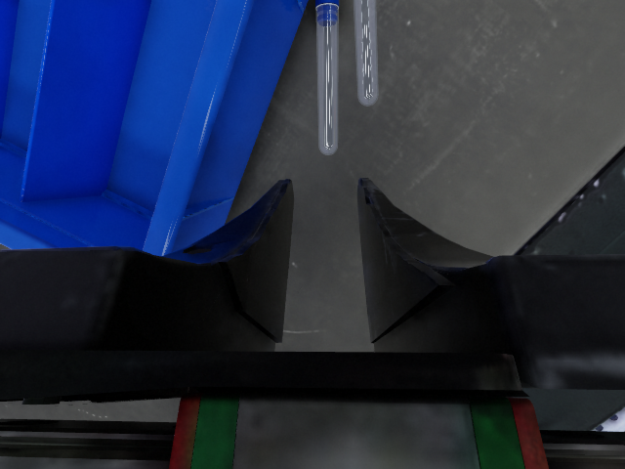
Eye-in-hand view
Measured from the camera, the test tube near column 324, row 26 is 172mm away.
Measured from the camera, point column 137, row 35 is 188mm away.
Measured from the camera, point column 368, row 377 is 28mm away.
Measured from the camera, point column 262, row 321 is 94mm away.
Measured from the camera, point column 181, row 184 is 128mm away.
